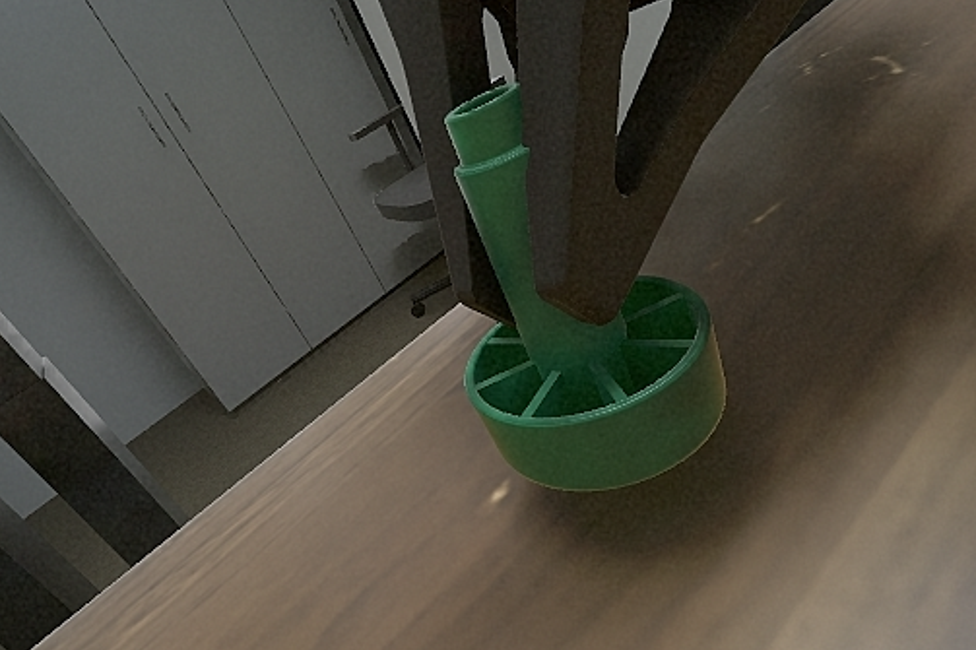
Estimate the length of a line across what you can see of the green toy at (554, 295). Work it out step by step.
Real size ≈ 4.9 cm
Opposite edges: (450, 112), (658, 475)
Size in pixels = √((658 − 450)² + (475 − 112)²) = 418 px
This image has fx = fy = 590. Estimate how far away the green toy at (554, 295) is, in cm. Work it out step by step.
Depth = focal length × real size ÷ size in pixels = 590 × 4.9 ÷ 418 = 6.9 cm
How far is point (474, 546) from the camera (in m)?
0.094
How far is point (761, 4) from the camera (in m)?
0.083
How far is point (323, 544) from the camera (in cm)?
11.1
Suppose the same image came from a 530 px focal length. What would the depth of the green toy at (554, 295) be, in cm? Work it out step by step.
Depth = focal length × real size ÷ size in pixels = 530 × 4.9 ÷ 418 = 6.2 cm
